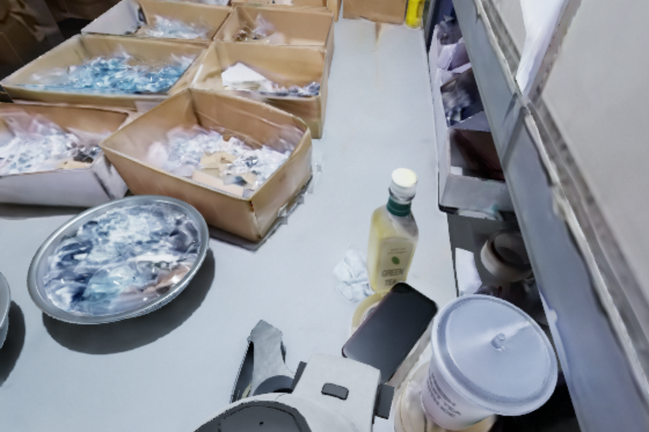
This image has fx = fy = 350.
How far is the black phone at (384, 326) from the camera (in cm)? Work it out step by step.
Actual span ≈ 8.3 cm
Edge pixels: (368, 315), (413, 346)
Span in the image = √((413 - 368)² + (346 - 315)²) = 55 px
Distance = focal length × actual span / span in the image = 350 × 8.3 / 55 = 52.8 cm
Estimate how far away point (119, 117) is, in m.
0.75
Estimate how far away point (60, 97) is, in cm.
75.3
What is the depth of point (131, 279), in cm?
55.3
